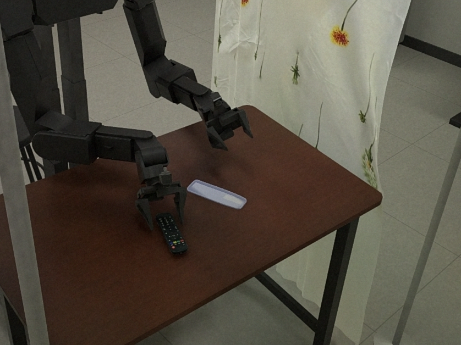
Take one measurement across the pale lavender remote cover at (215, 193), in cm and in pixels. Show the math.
True size: about 16.3 cm
Edges: (189, 184), (244, 204)
Size in pixels = sqrt((244 - 189)^2 + (204 - 184)^2) = 59 px
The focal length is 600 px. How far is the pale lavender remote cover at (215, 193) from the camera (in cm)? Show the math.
Depth = focal length * true size / size in pixels = 600 * 16.3 / 59 = 165.8 cm
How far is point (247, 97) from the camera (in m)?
2.16
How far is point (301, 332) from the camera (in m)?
2.17
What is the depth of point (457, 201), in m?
2.84
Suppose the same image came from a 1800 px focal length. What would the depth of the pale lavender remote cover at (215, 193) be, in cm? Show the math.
Depth = focal length * true size / size in pixels = 1800 * 16.3 / 59 = 497.3 cm
